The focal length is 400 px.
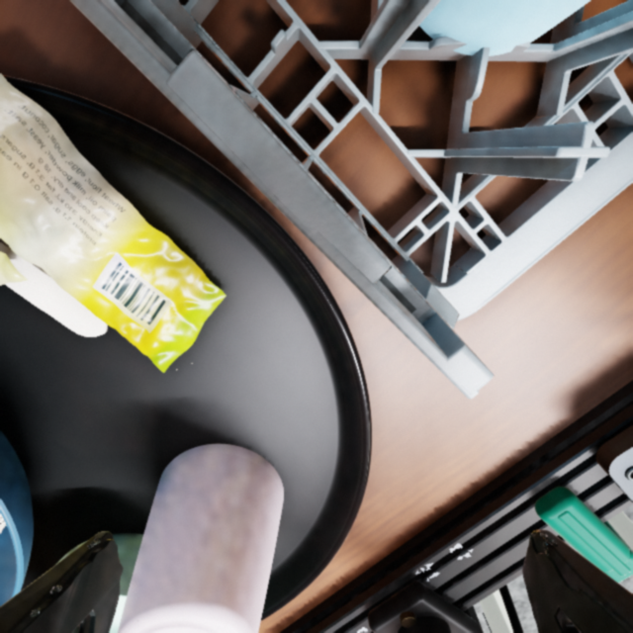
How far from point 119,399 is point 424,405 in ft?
0.564

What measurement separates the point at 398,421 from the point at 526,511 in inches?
3.81

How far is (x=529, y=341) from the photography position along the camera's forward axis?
22.2 cm

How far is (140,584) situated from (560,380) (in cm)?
23.7

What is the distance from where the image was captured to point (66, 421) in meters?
0.223

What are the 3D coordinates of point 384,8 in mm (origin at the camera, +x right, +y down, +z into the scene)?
(19, -84, 110)

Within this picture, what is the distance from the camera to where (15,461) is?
0.202 metres

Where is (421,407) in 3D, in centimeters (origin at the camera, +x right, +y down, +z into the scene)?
(6.2, 5.4, 23.5)

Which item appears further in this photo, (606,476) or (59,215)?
(606,476)

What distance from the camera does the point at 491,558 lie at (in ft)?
0.851

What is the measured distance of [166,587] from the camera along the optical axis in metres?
0.162

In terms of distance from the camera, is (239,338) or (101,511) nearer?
(239,338)

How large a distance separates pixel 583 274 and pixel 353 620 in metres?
0.271

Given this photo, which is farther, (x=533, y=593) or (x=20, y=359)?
(x=20, y=359)

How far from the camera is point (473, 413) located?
0.782 ft

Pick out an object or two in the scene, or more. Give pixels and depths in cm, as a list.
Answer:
- grey dishwasher rack [417, 305]: 12.6 cm
- pale pink cup [213, 577]: 16.7 cm

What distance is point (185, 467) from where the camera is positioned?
8.61 inches

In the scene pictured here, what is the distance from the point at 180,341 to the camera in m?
0.197
